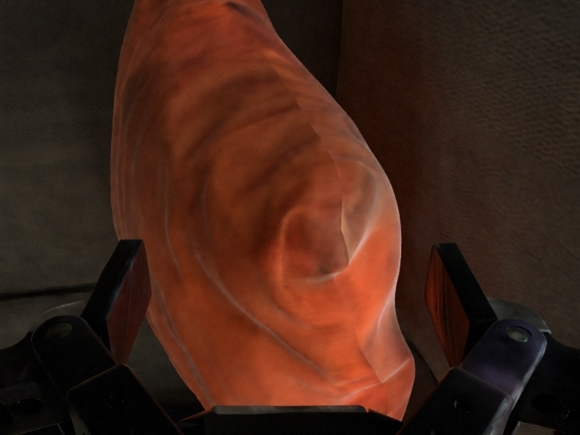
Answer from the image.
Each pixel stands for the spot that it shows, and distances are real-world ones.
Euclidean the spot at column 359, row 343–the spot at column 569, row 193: 0.11 metres
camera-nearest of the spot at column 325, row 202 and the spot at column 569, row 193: the spot at column 325, row 202
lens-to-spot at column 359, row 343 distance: 0.23 metres
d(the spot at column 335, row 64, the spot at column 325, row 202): 0.35 metres
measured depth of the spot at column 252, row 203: 0.20 metres
